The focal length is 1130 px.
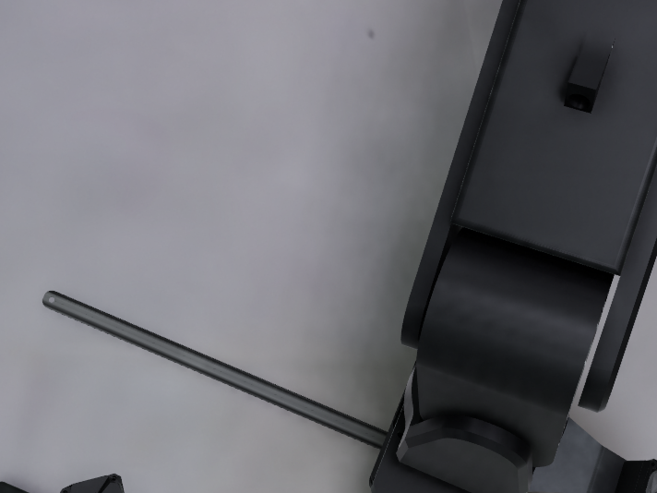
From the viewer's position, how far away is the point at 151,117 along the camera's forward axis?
2.375 feet

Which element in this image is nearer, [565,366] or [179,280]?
[565,366]

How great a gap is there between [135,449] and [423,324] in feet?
0.969

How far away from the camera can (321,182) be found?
2.345 ft

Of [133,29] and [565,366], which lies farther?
[133,29]

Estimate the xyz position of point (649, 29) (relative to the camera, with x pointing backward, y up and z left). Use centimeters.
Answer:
(-38.2, 7.3, -10.8)

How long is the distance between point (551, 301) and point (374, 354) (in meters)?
0.289

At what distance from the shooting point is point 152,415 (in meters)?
0.654

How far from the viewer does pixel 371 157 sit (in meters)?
0.723

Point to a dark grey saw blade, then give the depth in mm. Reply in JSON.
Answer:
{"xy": [295, 405], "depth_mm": 660}

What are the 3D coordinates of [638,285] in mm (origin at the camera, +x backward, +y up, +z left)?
(-390, -13, -106)

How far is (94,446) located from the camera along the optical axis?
64.5 cm

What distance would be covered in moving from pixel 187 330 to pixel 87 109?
0.535 ft

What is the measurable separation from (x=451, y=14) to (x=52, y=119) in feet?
0.904

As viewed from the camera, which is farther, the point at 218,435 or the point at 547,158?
the point at 218,435

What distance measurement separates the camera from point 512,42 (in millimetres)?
394

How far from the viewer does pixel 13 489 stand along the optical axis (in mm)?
624

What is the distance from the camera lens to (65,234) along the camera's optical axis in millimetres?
691
